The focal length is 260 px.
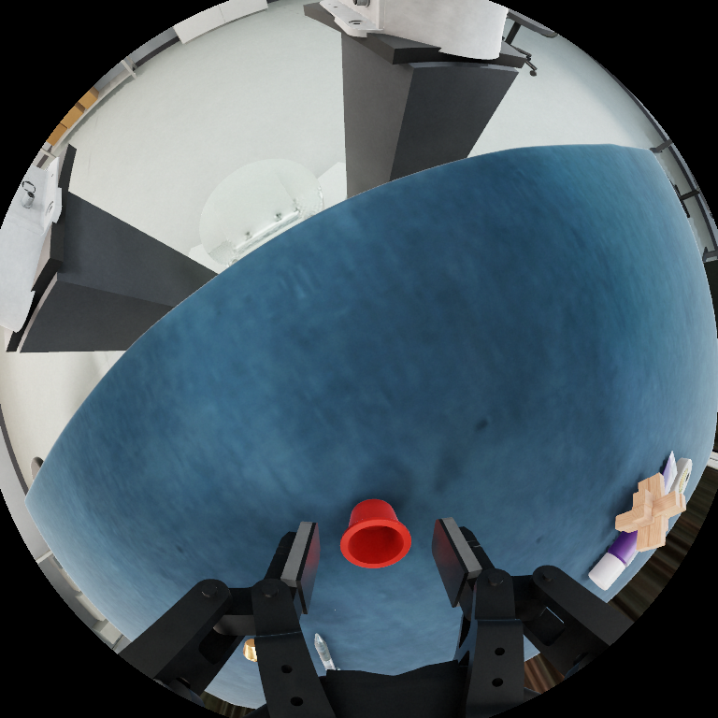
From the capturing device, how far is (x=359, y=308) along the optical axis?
0.120 m

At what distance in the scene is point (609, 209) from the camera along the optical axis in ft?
0.395

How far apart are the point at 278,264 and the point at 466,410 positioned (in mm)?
118

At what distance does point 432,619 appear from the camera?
12.8cm

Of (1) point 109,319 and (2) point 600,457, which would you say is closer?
(2) point 600,457

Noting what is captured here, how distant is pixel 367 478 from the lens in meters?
0.122

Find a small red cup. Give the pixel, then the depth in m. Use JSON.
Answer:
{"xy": [391, 540], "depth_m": 0.108}

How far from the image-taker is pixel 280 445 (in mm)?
121

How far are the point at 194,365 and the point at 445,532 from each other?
141mm

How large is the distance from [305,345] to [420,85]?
0.251 meters

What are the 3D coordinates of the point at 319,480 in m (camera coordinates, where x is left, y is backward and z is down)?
(0.020, -0.122, 0.061)

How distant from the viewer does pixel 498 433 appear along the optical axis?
123 millimetres

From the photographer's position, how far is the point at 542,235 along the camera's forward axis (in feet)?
0.394

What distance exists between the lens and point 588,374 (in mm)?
124

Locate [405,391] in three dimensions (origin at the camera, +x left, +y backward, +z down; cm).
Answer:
(-2.2, -12.1, 1.5)

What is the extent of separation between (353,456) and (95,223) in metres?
0.389

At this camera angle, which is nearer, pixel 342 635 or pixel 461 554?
pixel 461 554

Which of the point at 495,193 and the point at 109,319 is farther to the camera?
the point at 109,319
